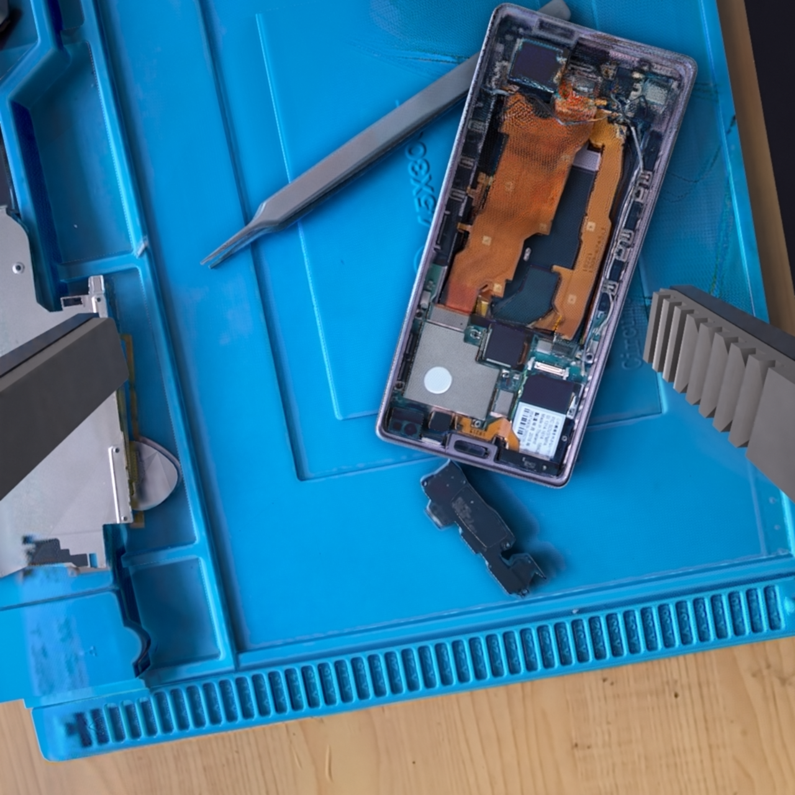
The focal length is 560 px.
Query: Fingertips: closer than 6cm to the grey tweezers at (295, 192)? Return a boolean.
Result: false
Query: Fingertips: closer than 8cm to the opened phone chassis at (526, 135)? Return a boolean.
Result: false
Query: Fingertips: closer than 6cm to the black speaker assembly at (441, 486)? Return a boolean.
Result: false
Query: Fingertips: closer than 6cm to the surface at (500, 541)? Return a boolean.
Result: false
Query: Fingertips: closer than 30cm to the surface at (225, 787)? Return a boolean.
Result: true
Query: Fingertips: closer than 26cm to the surface at (104, 199)? Return a boolean.
Result: true
